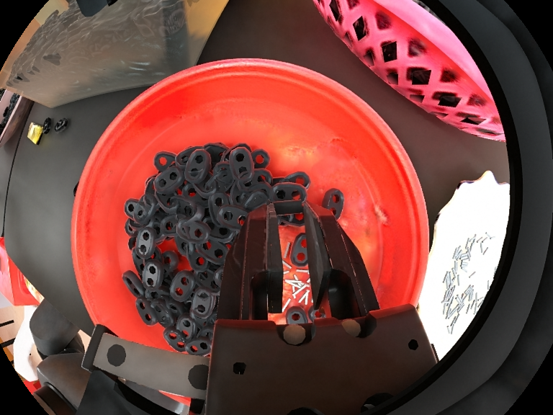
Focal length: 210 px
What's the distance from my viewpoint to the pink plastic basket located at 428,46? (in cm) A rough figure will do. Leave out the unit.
6
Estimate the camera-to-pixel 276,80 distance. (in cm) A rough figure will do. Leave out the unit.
12
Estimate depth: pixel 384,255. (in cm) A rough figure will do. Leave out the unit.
12
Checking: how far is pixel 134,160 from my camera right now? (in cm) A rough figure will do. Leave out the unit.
13
